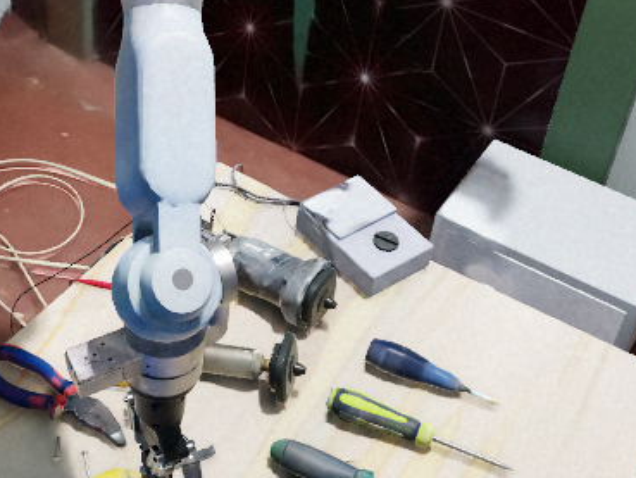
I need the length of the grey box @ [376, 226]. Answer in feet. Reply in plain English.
Around 0.5 ft, longest side.
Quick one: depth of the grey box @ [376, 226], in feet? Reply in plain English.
About 5.1 ft from the camera.
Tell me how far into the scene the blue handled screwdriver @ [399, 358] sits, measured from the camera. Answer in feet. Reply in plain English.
About 4.6 ft.
